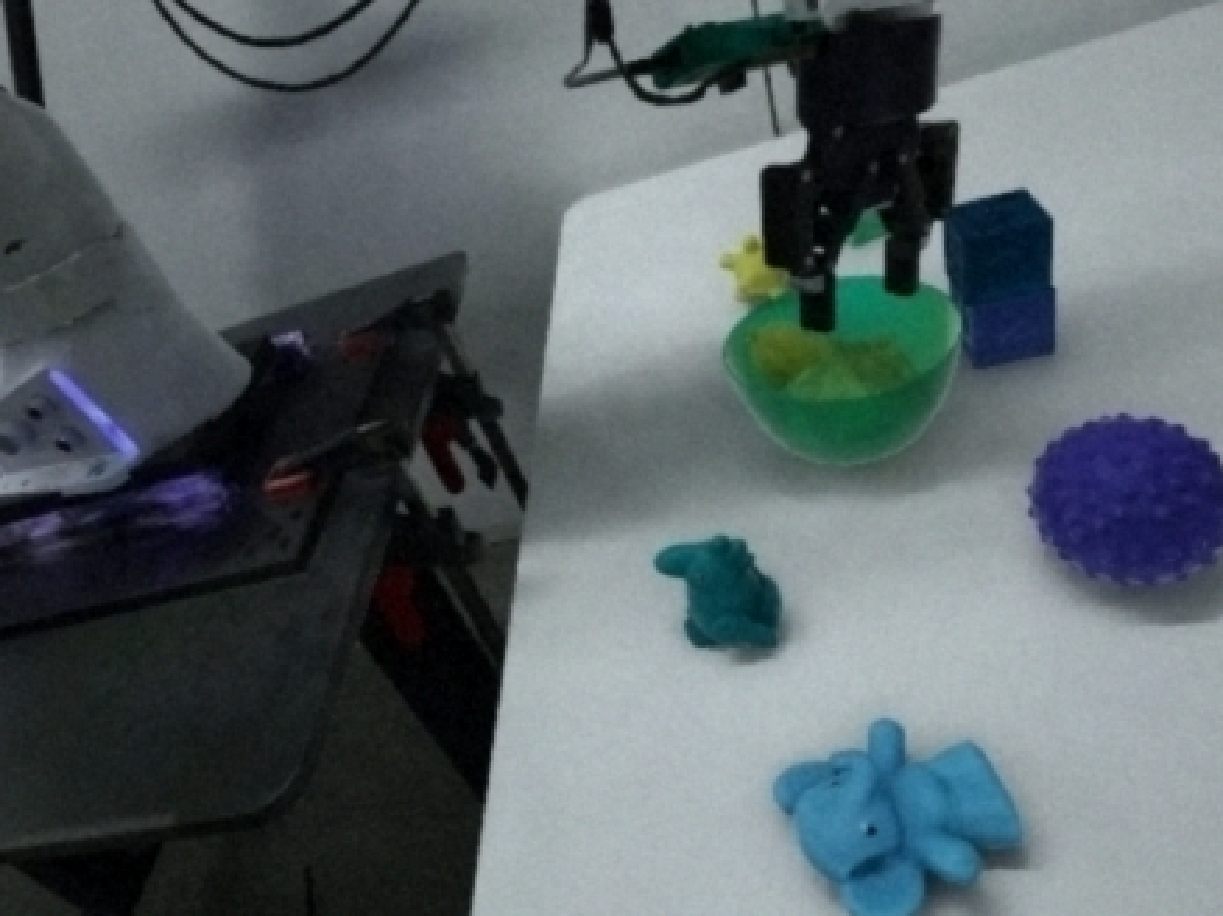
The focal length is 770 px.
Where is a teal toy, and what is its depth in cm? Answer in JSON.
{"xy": [719, 615], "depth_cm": 43.1}
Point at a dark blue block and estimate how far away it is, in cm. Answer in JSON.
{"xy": [978, 255], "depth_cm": 51.8}
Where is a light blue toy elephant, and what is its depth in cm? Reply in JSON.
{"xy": [956, 794], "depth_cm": 32.6}
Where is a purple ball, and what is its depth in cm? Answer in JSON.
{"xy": [1087, 492], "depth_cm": 36.9}
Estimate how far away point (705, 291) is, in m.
0.797
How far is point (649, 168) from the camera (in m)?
1.118
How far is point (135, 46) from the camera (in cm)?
107.3
